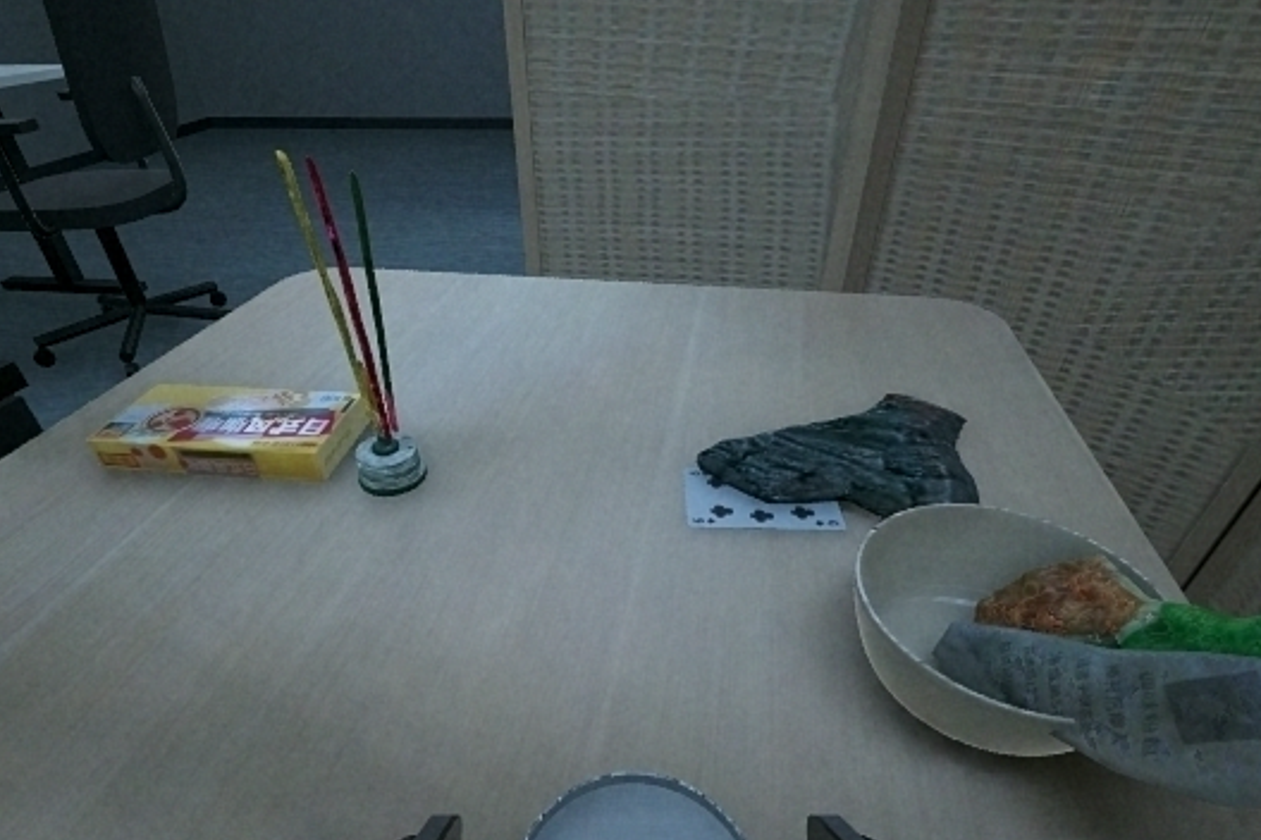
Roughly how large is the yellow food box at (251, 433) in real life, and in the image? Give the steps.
Actual size ≈ 16.0 cm
Edges: (102, 426), (358, 438)
Size in pixels = √((358 − 102)² + (438 − 426)²) = 256 px
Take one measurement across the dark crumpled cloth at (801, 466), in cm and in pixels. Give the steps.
Actual size ≈ 15.2 cm
Edges: (716, 478), (954, 446)
Size in pixels = √((954 − 716)² + (478 − 446)²) = 240 px
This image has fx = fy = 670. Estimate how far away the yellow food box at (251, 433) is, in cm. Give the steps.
Distance = focal length × actual size / size in pixels = 670 × 16.0 / 256 = 41.9 cm
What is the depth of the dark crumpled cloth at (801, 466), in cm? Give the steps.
Distance = focal length × actual size / size in pixels = 670 × 15.2 / 240 = 42.4 cm
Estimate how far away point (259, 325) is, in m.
0.611
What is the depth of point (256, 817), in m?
0.253
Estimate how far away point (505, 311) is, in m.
0.625
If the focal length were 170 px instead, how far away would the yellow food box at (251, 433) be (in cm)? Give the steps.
Distance = focal length × actual size / size in pixels = 170 × 16.0 / 256 = 10.6 cm
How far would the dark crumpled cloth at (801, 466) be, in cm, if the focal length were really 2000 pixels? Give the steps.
Distance = focal length × actual size / size in pixels = 2000 × 15.2 / 240 = 126.7 cm
